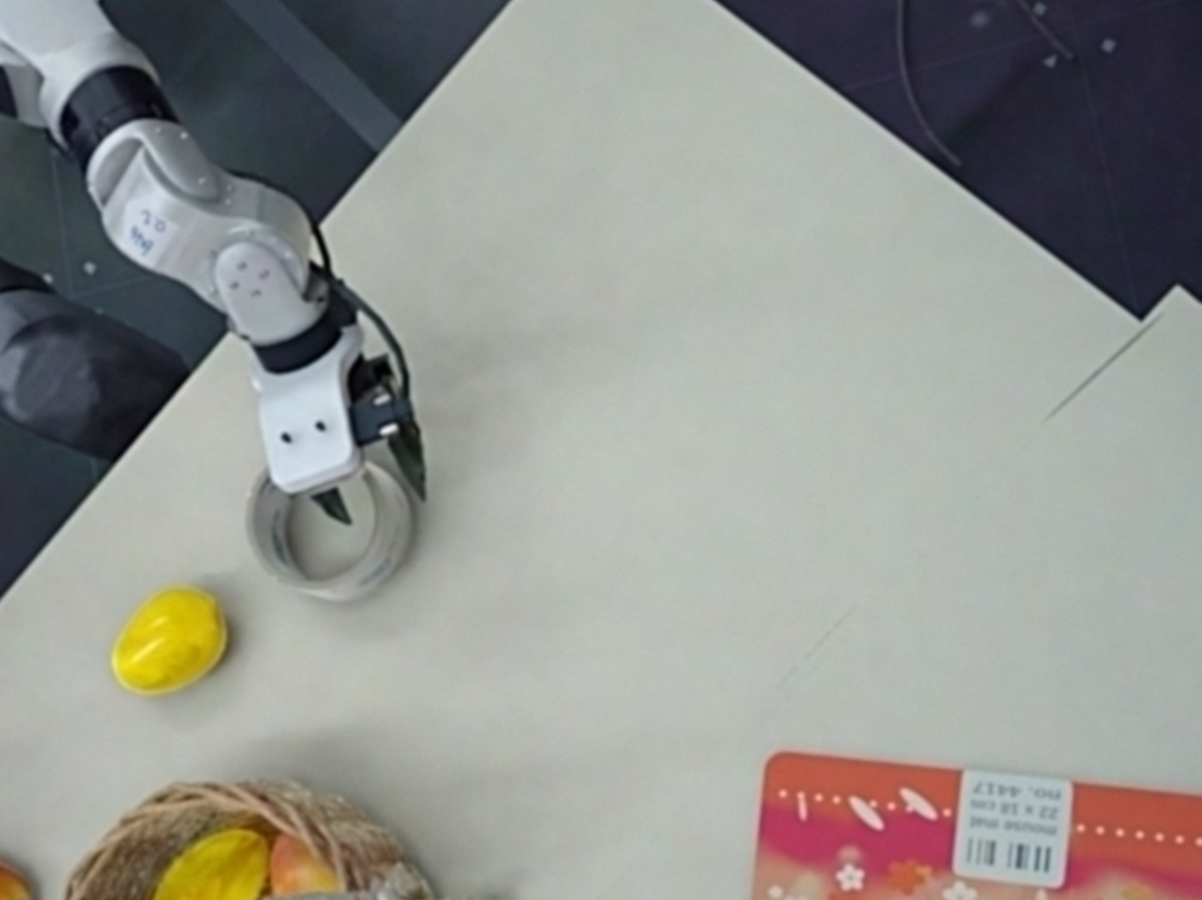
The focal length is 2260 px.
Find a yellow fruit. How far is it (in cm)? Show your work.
Pixel: (163, 663)
Edge pixels: (126, 686), (214, 599)
Apparent size = sqrt((214 - 126)^2 + (686 - 599)^2) = 124 px
Physical size: about 7.3 cm
Depth = focal length * physical size / apparent size = 2260 * 7.3 / 124 = 133.0 cm
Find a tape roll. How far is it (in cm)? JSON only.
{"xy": [271, 545], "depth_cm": 133.1}
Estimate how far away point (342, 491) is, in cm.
135.0
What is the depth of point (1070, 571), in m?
1.204
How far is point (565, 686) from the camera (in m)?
1.289
